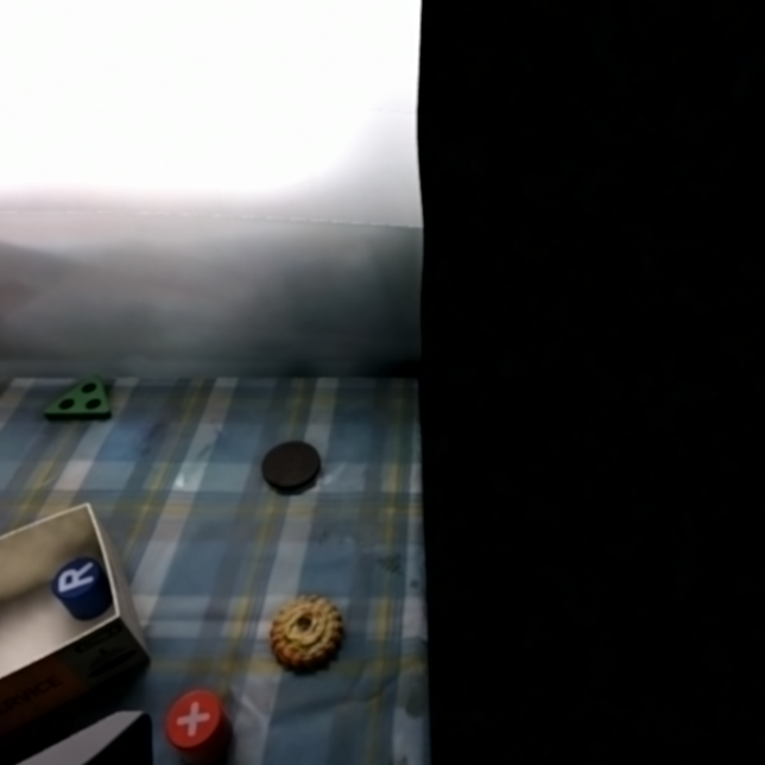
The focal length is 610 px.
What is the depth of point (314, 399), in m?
0.535
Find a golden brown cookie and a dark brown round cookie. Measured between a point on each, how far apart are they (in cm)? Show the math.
Golden brown cookie: pixel (299, 636), depth: about 37.3 cm
Dark brown round cookie: pixel (289, 466), depth: about 47.3 cm
Difference in the image plane: about 9.3 cm
Depth difference = 47.3 - 37.3 = 10.0 cm
Total distance = sqrt(difference in the image plane^2 + depth difference^2) = sqrt(9.3^2 + 10.0^2) = 13.7 cm
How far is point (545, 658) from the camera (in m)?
1.110
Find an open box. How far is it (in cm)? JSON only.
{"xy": [42, 663], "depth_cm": 32.1}
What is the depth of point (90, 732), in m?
0.077
